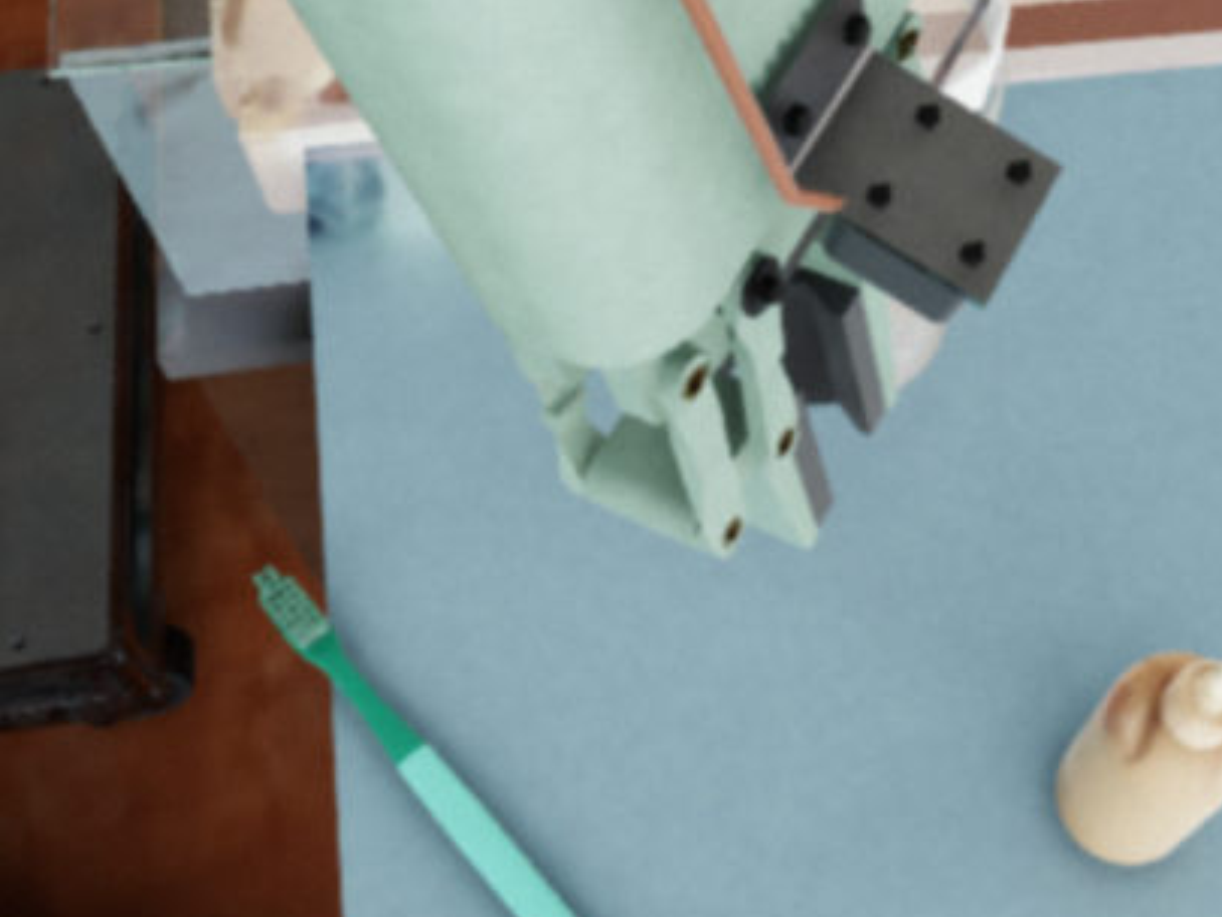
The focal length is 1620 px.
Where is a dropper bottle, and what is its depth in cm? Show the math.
Pixel: (1139, 818)
Edges: (1100, 706), (1209, 815)
Apparent size = √((1209 − 1100)² + (815 − 706)²) = 154 px
True size ≈ 3.6 cm
Depth = focal length × true size / apparent size = 1620 × 3.6 / 154 = 37.9 cm
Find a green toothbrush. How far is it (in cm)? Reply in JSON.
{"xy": [529, 900], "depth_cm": 42.6}
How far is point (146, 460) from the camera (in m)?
1.309
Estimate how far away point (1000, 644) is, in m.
0.477
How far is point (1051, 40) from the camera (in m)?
0.586
